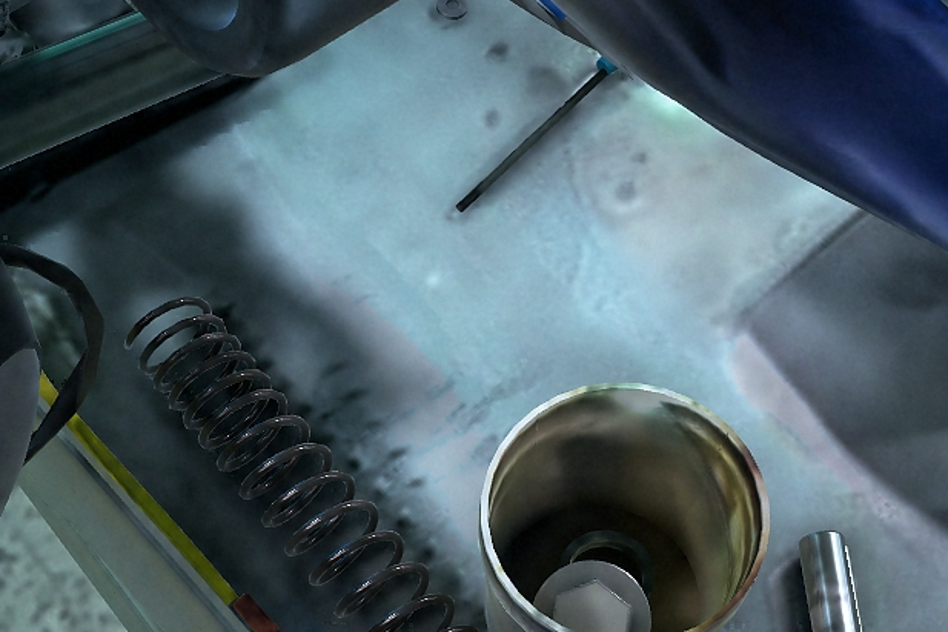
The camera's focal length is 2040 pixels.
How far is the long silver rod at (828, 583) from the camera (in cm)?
72.0
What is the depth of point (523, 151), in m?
0.810
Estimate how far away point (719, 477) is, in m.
0.684
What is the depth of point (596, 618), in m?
0.673
